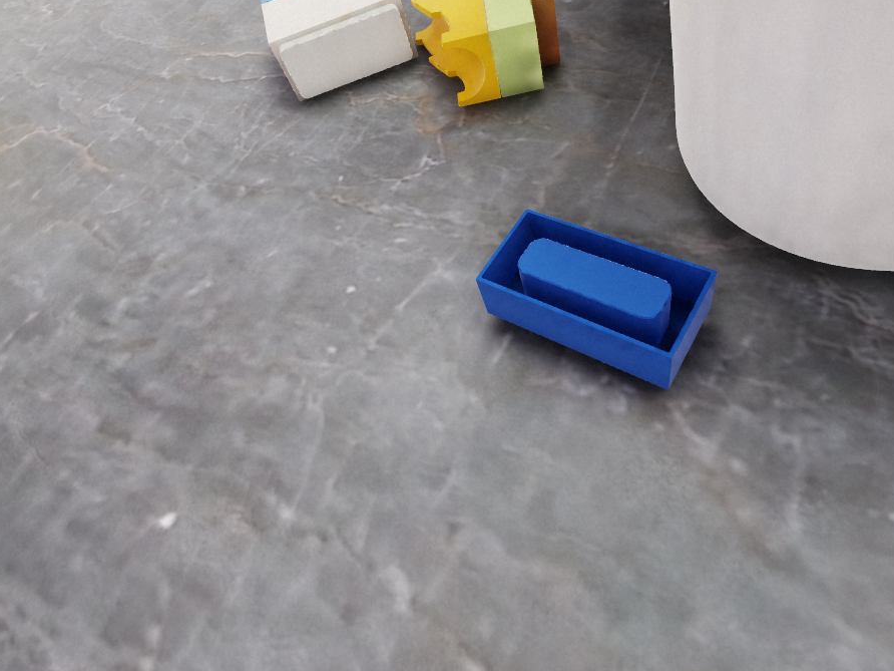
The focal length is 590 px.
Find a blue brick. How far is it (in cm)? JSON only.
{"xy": [653, 321], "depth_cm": 16.6}
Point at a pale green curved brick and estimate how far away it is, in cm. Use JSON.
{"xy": [505, 2], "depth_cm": 24.9}
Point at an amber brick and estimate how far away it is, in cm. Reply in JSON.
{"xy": [458, 55], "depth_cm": 28.1}
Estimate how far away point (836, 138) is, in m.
0.138
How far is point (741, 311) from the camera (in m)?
0.187
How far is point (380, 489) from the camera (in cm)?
17.9
